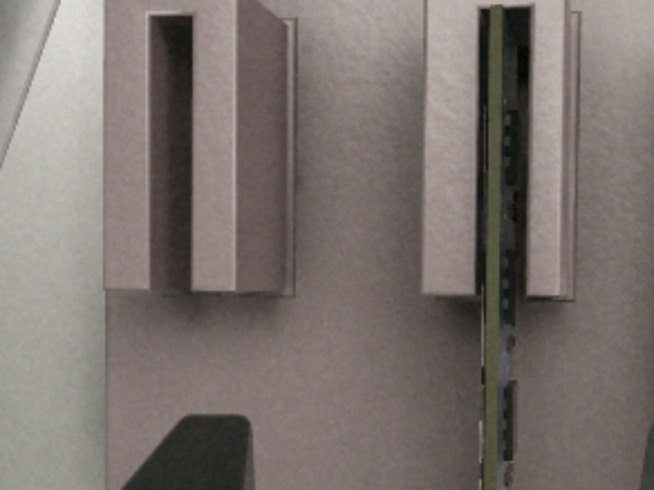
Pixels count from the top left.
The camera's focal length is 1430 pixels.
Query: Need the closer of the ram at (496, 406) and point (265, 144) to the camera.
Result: the ram at (496, 406)
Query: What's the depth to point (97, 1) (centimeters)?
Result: 19.3 cm
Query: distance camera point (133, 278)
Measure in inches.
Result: 6.2 in
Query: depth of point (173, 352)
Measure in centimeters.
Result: 18.4 cm
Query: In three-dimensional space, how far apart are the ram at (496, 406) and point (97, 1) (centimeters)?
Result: 8.3 cm
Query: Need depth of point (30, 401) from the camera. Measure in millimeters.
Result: 194 mm
